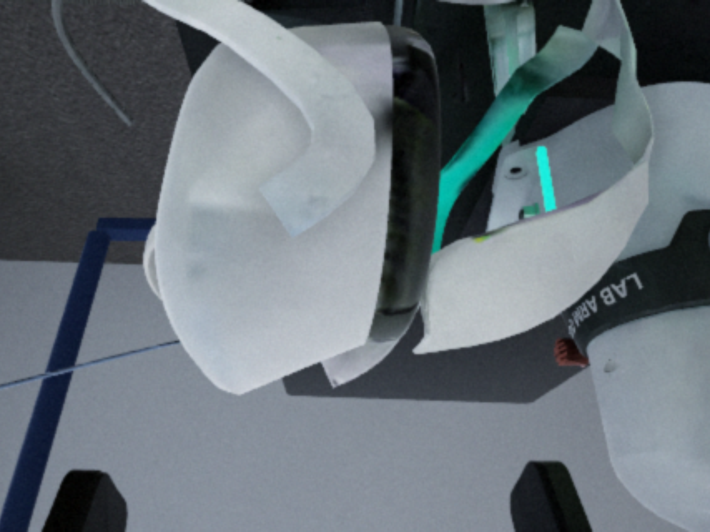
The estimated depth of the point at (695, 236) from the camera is 11 inches.
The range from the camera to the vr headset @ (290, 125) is 6 inches.
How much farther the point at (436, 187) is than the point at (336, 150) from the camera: 1 inch.
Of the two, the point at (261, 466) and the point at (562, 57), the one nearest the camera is the point at (562, 57).
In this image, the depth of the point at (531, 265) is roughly 8 inches.
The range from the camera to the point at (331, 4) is 11 inches.
